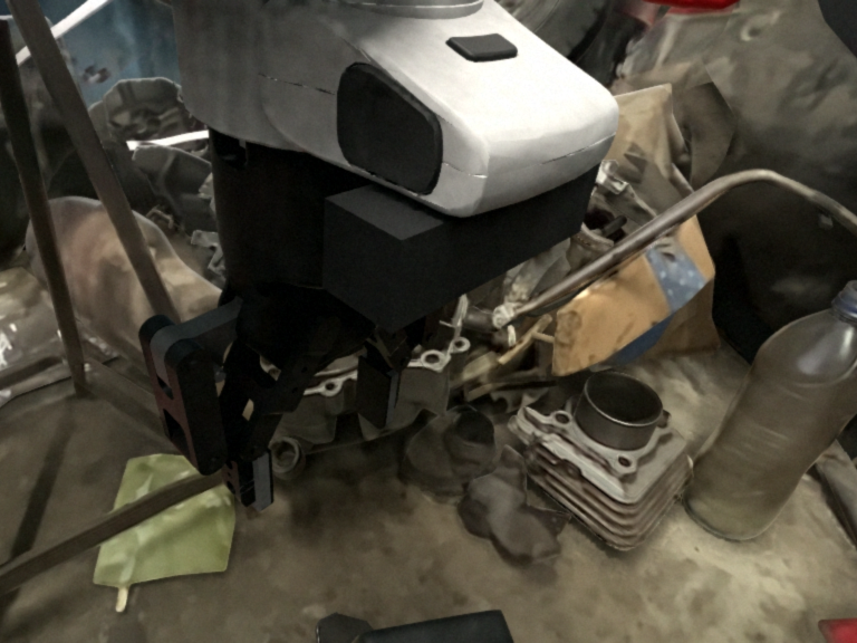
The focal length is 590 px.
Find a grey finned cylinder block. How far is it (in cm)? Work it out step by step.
Location: (638, 481)
Edges: (556, 502), (657, 394)
Apparent size = √((657 − 556)² + (502 − 394)²) = 148 px
True size ≈ 14.2 cm
Distance from the camera = focal length × true size / apparent size = 590 × 14.2 / 148 = 56.6 cm
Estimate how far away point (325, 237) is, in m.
0.142
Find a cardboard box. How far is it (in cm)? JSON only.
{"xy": [626, 299], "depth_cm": 56.2}
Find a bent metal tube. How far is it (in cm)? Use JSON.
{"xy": [595, 268], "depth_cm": 52.4}
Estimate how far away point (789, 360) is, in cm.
46.6
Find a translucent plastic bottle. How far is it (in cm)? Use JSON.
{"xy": [793, 393], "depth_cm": 46.4}
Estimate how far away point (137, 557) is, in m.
0.484
